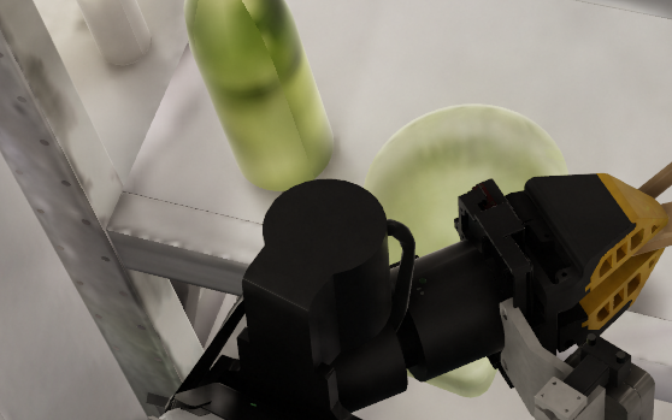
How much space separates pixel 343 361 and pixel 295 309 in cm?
7.6

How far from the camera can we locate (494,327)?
4.024 feet

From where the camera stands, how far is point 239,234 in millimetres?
1604

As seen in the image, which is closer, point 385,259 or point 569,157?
point 385,259

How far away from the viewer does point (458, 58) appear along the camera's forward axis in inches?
64.65

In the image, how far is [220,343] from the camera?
1.207 metres

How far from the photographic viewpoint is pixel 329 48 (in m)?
1.663

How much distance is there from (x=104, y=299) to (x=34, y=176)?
0.534 feet

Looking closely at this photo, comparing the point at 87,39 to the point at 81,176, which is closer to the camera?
the point at 81,176

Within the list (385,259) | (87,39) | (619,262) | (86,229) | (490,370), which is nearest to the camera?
(385,259)

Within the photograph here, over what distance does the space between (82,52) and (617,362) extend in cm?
125.2

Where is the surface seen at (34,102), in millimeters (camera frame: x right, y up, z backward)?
(-176, 63, -1492)

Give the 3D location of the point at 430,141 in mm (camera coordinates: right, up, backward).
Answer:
(56, 41, -1525)

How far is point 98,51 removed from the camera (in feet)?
7.751

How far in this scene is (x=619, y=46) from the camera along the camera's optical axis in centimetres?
162.5

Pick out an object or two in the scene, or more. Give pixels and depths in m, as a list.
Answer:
- green drink bottle (278, 148): 1.565 m

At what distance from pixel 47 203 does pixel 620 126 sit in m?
0.363

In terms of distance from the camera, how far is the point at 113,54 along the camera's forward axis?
2331mm
